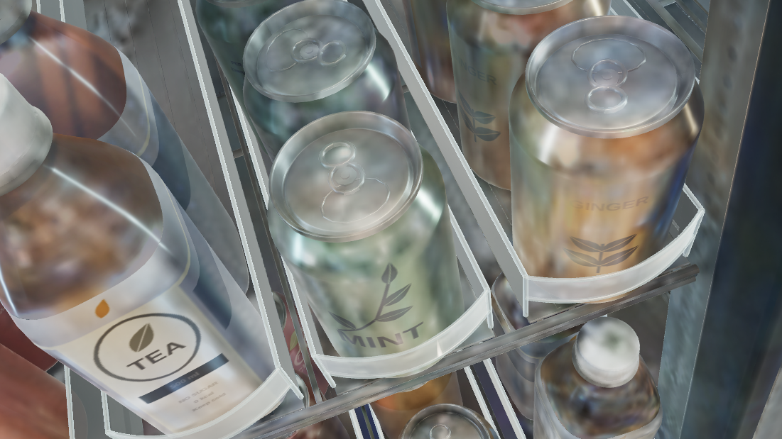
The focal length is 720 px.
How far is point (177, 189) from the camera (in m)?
0.29
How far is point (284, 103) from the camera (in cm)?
27.6
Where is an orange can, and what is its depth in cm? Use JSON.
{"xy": [629, 133], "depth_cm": 23.0}
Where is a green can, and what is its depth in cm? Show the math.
Location: (339, 179)
Opposite edges: (276, 247), (450, 219)
Size in the image = √((450 − 276)² + (247 − 219)²) = 176 px
Real size ≈ 6.2 cm
Depth = focal length × real size / size in the image = 720 × 6.2 / 176 = 25.4 cm
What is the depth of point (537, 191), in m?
0.27
